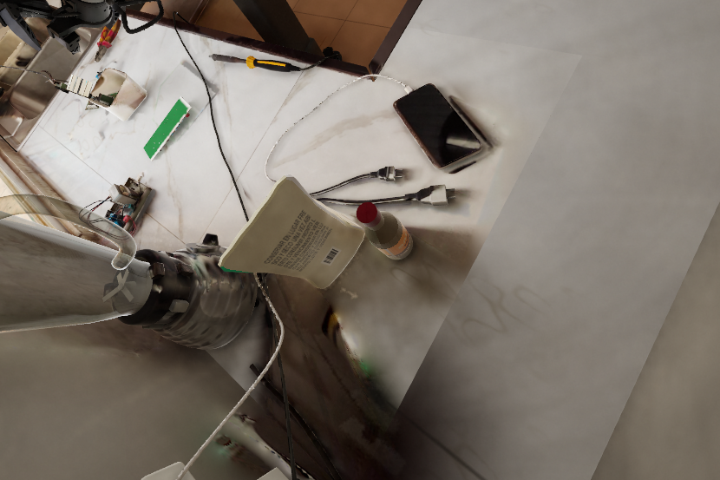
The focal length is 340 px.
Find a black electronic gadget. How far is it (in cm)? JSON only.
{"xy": [435, 122], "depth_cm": 56.2}
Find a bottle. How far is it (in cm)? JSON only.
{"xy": [398, 238], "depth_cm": 44.6}
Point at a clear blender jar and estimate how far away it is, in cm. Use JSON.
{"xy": [58, 269], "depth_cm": 34.4}
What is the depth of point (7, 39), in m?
1.425
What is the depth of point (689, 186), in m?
0.415
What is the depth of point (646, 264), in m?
0.407
